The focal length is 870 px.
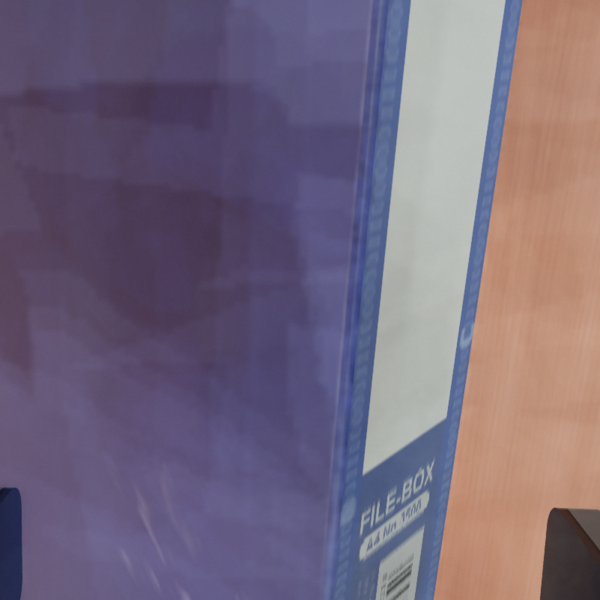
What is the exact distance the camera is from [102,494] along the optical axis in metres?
0.173

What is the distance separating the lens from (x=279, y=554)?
0.142 meters

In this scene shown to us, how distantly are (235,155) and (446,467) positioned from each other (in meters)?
0.070

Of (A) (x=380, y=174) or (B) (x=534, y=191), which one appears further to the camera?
(B) (x=534, y=191)

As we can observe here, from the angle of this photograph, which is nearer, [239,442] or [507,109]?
[239,442]

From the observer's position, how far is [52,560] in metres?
0.195

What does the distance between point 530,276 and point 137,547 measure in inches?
18.50

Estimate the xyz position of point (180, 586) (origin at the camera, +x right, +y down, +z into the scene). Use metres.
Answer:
(-0.023, 0.054, 0.164)

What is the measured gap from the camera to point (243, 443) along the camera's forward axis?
5.54 inches

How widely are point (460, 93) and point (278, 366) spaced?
4.8 cm

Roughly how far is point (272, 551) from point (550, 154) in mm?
472

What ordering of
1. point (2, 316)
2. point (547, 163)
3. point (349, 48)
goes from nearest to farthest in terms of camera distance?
point (349, 48), point (2, 316), point (547, 163)

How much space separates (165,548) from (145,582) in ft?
0.042

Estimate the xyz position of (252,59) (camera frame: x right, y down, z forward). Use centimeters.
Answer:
(-0.7, -3.3, 11.8)

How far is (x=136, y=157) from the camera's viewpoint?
0.139m

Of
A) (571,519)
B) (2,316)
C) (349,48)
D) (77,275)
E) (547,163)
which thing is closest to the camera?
(349,48)

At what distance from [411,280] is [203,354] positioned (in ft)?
0.121

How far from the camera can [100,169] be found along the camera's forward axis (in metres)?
0.146

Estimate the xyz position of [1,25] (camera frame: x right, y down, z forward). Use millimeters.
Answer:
(-53, -49, 154)

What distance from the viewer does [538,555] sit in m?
0.652

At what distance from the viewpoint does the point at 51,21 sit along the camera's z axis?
14.4cm

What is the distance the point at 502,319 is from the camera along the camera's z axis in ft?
2.029
